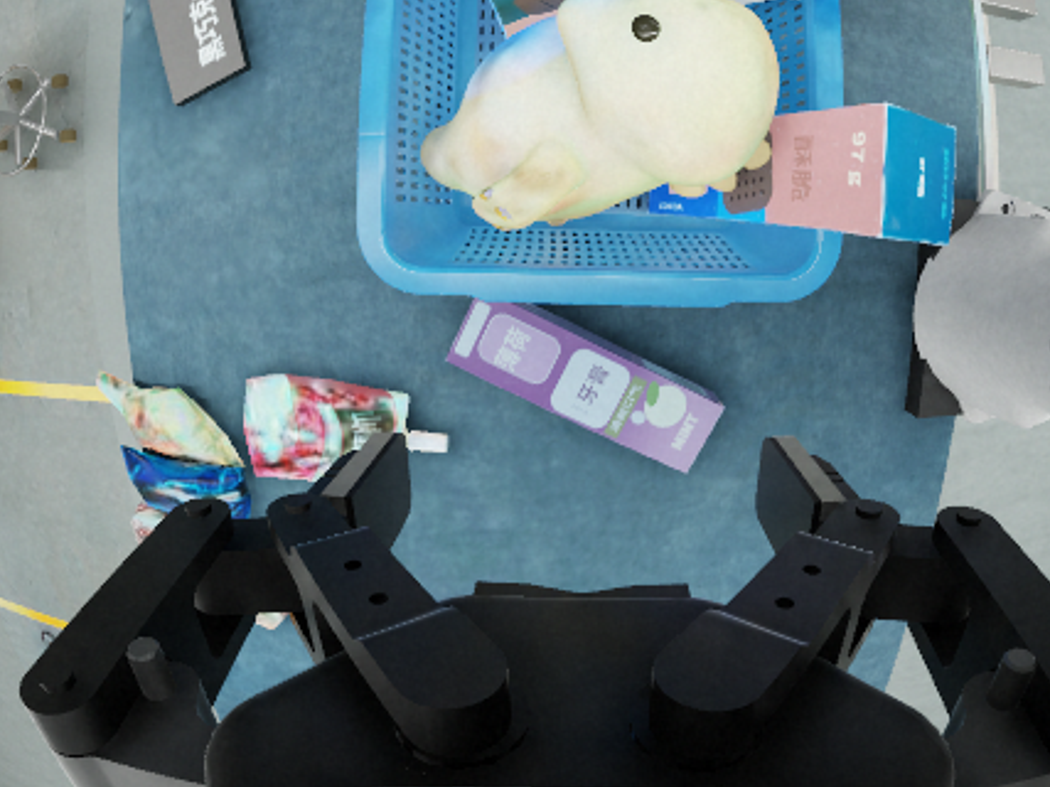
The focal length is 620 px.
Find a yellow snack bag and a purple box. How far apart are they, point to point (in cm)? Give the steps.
Yellow snack bag: pixel (148, 416), depth ≈ 41.3 cm
Purple box: pixel (630, 404), depth ≈ 41.3 cm
Difference in the image plane ≈ 38.0 cm
Depth difference = 41.3 - 41.3 = 0.0 cm
Straight-line distance = sqrt(difference in the image plane^2 + depth difference^2) = sqrt(38.0^2 + 0.0^2) = 38.0 cm
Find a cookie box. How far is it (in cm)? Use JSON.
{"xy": [879, 170], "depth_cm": 21.8}
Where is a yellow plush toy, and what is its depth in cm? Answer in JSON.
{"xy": [702, 111], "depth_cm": 24.3}
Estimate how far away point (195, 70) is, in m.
0.389
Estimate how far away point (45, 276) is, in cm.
115.3
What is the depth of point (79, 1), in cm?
104.1
